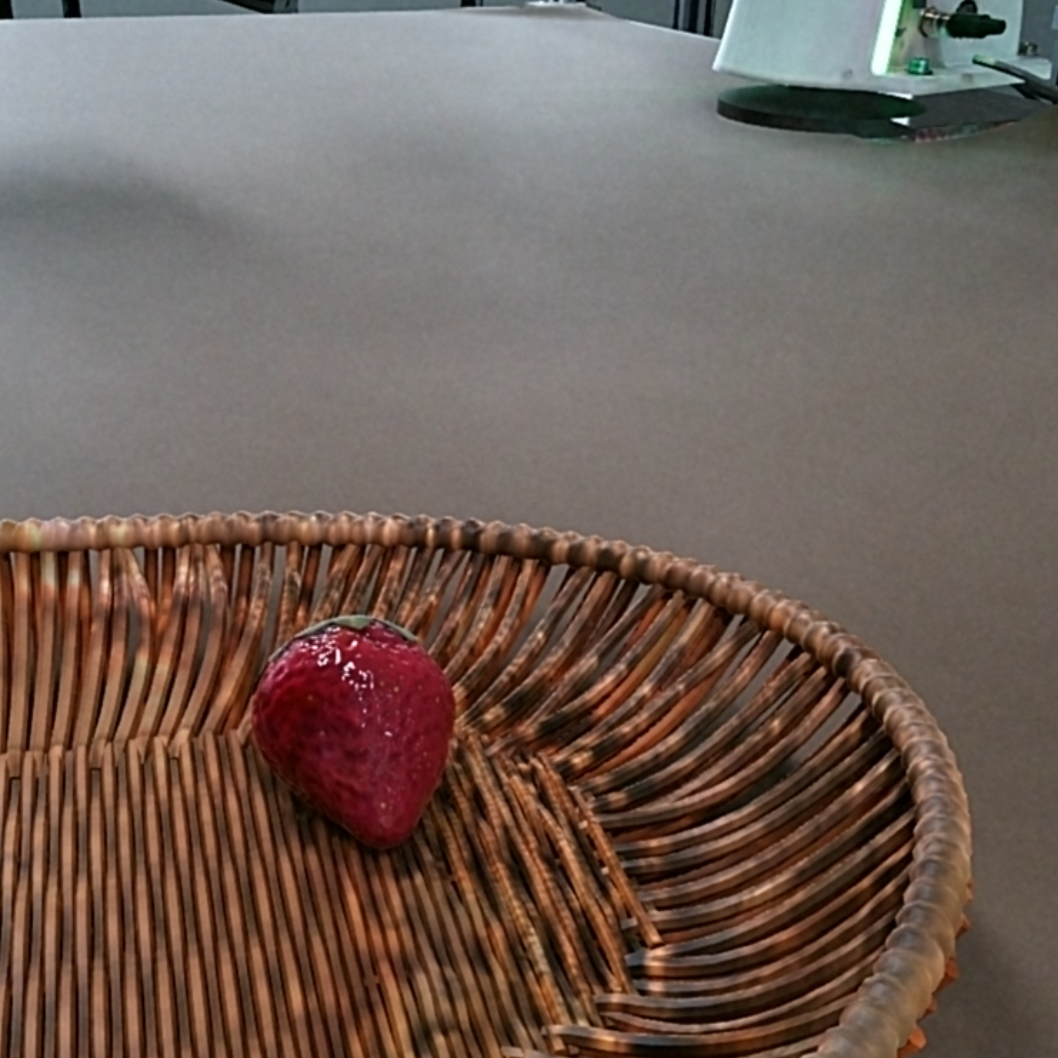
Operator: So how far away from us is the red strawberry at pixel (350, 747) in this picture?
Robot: 8.6 inches
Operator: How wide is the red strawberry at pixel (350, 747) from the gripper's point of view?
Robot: 1.3 inches
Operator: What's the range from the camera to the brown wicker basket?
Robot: 7.6 inches
